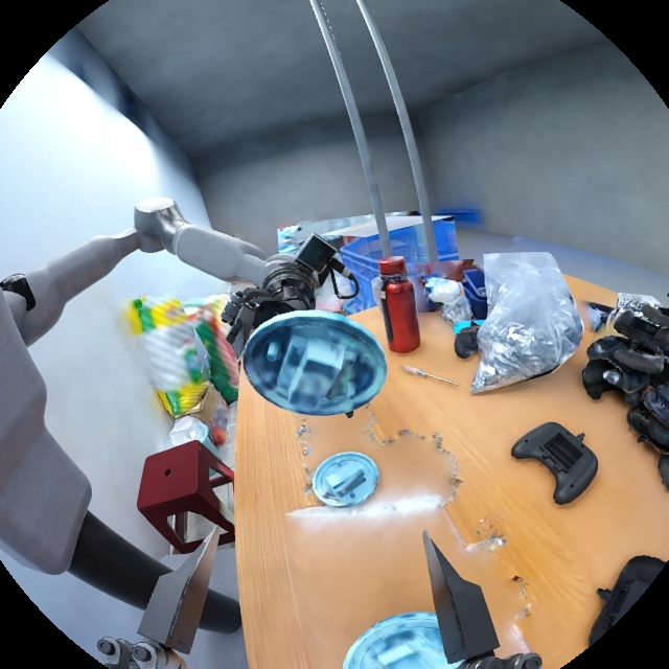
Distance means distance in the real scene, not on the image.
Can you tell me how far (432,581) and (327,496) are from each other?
10.97 inches

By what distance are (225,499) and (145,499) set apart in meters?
0.525

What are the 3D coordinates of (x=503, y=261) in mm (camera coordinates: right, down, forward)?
(325, -140, 455)

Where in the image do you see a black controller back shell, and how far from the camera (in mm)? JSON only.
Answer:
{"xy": [559, 446], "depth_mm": 260}

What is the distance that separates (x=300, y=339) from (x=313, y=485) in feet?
0.874

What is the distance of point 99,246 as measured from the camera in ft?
1.204

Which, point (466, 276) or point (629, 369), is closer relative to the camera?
point (629, 369)

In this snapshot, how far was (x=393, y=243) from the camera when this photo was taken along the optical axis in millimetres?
1005

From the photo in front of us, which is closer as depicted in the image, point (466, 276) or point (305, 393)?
point (305, 393)

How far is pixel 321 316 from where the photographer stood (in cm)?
14.1

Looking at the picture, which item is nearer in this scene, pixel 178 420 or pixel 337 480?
pixel 337 480

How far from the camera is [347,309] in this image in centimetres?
149.7

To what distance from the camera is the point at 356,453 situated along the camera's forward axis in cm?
36.9

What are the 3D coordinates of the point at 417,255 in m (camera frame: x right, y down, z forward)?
(0.337, -0.320, 1.063)

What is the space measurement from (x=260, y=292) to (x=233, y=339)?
65 millimetres

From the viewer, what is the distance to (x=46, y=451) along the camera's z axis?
0.700 feet

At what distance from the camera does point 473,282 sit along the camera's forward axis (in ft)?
1.984

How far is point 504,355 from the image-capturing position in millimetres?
378
